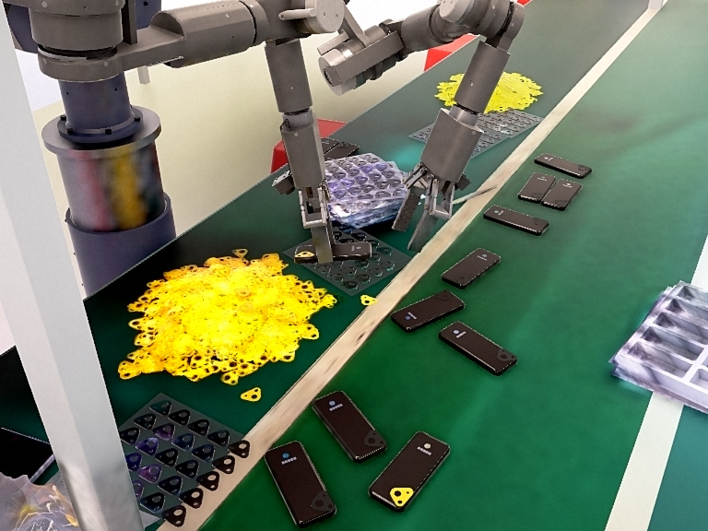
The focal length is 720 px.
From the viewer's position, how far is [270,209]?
1.34 m

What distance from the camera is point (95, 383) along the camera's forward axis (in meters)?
0.56

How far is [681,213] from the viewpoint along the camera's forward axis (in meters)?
1.33

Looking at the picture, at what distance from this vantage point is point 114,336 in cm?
104.0

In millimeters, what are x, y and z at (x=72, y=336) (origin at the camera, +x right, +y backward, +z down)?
(-205, -523, 52)

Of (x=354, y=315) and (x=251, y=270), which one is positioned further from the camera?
(x=251, y=270)

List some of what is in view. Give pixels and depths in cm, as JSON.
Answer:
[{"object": "black phone cover", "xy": [541, 190], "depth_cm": 138.9}]

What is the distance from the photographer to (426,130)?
1.63 m

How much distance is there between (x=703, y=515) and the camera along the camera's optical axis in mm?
786

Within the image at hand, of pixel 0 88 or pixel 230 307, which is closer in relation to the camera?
pixel 0 88

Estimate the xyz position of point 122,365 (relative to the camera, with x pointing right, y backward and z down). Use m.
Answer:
(-0.319, -0.987, 0.137)

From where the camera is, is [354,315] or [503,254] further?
[503,254]

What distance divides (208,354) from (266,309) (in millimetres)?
115

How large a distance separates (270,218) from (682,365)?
727mm

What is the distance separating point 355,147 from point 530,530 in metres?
0.96

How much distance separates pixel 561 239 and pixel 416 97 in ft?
2.30

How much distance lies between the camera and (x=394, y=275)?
116.6cm

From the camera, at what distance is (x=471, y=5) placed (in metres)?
0.93
